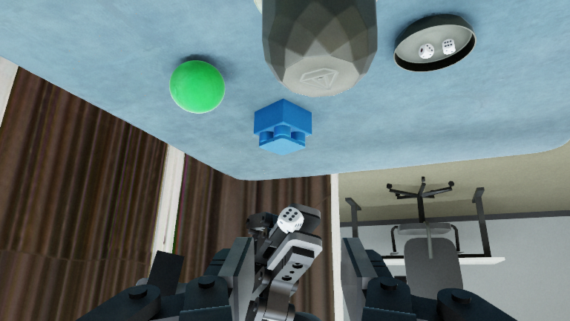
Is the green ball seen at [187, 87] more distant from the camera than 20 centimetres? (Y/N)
Y
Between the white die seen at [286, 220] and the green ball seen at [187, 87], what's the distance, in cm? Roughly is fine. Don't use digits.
Twenty-six centimetres
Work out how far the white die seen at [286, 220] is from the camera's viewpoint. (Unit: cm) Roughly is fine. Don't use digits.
Twenty-one centimetres
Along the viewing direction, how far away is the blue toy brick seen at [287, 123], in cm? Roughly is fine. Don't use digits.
Fifty-two centimetres
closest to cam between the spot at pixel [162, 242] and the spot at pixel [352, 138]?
The spot at pixel [352, 138]
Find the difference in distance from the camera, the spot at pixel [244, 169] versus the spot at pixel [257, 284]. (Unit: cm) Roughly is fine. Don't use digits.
Sixty-two centimetres
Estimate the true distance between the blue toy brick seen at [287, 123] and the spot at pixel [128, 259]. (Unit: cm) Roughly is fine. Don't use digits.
Sixty-five centimetres
